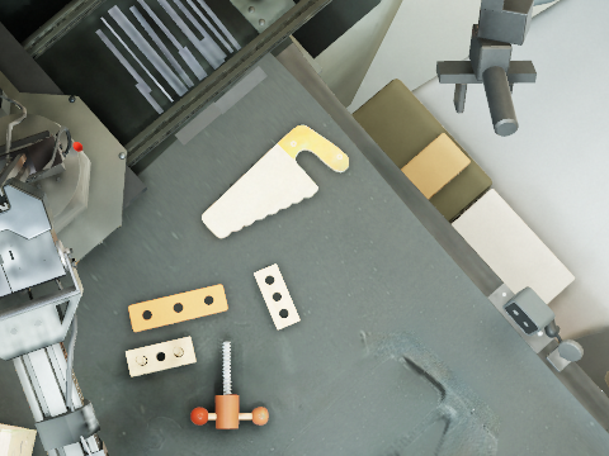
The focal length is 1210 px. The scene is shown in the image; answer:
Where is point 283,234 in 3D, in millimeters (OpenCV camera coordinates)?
(-24, 8, 1387)

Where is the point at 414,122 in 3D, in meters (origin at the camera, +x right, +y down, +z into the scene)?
(0.146, -0.141, 1.614)

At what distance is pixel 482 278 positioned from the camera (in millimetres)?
1388

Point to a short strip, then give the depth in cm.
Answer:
(274, 288), 137.0 cm

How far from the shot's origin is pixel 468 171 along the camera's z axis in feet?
5.262

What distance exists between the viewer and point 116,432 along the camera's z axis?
4.411 feet

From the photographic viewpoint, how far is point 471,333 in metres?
1.377

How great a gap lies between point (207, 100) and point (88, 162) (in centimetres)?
16.3

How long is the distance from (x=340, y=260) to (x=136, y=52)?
34.2 centimetres

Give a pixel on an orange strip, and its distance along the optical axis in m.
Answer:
[166, 313], 1.362 m

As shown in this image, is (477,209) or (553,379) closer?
(553,379)

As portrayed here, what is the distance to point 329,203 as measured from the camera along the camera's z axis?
4.575 feet

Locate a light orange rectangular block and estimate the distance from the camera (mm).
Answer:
[425, 170], 1591 mm

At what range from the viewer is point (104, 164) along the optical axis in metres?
1.358

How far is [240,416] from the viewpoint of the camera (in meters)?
1.337

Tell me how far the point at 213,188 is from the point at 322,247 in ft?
0.470

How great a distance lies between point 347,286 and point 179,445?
10.21 inches

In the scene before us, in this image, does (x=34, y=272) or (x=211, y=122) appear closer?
(x=34, y=272)

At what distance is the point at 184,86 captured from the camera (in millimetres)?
1411
